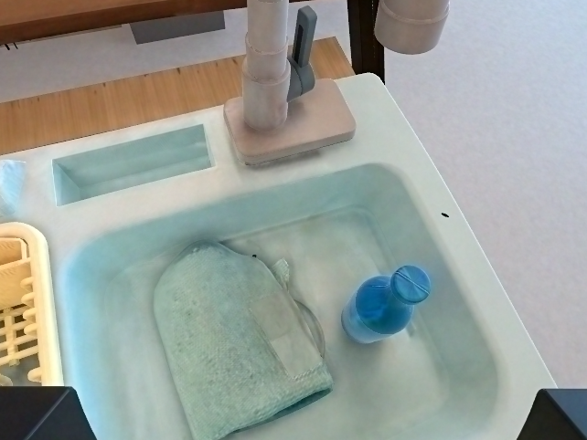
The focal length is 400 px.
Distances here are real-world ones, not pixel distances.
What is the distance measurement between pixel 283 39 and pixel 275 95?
34 millimetres

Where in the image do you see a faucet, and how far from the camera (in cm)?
(305,130), 25.3 cm

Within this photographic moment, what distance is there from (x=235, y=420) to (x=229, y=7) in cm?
29.2

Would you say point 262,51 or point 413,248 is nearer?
point 262,51

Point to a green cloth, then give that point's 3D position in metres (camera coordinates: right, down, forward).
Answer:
(229, 387), at (-0.037, 0.099, 0.242)

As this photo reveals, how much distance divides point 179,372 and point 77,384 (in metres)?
0.061

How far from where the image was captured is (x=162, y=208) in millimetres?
235

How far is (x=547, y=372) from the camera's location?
0.690 feet

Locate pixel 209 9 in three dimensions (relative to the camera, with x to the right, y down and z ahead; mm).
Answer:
(-65, -164, 304)

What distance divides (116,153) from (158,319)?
10.9 cm

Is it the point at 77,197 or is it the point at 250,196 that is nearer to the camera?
the point at 250,196

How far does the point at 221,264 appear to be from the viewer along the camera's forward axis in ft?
0.880

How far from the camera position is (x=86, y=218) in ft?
0.752

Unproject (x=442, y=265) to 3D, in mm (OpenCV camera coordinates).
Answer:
(90, 27, 238)

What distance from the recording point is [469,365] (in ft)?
0.773

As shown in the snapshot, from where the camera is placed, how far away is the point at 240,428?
0.237 m

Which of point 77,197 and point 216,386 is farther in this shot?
point 77,197

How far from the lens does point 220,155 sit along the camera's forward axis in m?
0.252

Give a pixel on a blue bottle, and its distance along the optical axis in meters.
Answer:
[378, 317], 0.208 meters

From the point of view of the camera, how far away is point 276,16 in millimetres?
178
